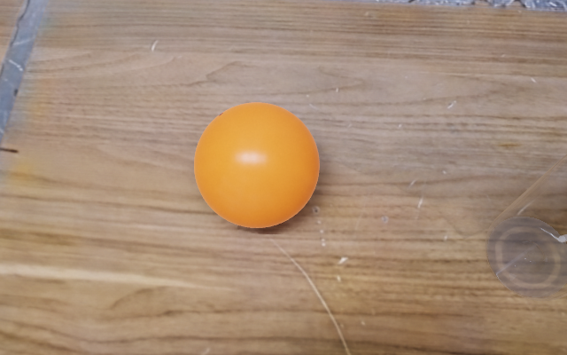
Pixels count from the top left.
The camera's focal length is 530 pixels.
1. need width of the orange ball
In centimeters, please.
7.2cm
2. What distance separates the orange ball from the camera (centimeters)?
28.5cm
